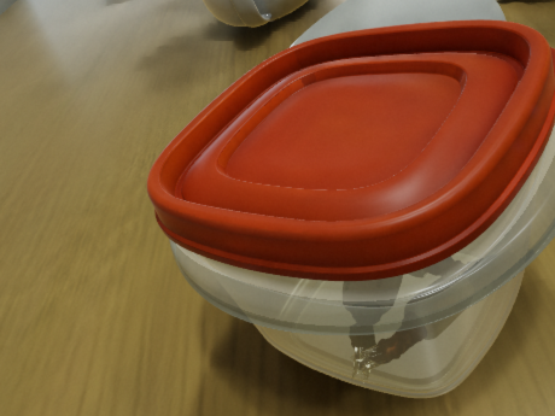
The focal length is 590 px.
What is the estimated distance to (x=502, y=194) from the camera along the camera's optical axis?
0.467 feet

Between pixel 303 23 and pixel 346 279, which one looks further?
pixel 303 23

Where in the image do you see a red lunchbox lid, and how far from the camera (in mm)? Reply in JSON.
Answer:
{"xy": [402, 101], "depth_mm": 185}

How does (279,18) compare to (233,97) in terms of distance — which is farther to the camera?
(279,18)

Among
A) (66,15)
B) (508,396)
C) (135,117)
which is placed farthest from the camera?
(66,15)

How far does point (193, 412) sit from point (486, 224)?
133 mm

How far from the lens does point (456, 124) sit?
16.0 centimetres

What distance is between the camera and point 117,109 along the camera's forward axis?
1.650 feet

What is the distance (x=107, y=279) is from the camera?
0.997 ft

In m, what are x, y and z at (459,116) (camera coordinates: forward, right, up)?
(0.163, 0.048, 0.025)

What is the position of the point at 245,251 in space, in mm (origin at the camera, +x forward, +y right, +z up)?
(153, -8, -11)

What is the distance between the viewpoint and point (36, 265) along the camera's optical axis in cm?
33.7

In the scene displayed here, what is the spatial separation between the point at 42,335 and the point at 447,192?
0.731ft

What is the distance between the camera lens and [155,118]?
18.04 inches

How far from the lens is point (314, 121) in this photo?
0.195 meters

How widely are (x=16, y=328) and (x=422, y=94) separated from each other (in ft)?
0.753

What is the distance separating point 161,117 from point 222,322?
9.68 inches

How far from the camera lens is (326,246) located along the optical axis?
0.137 metres
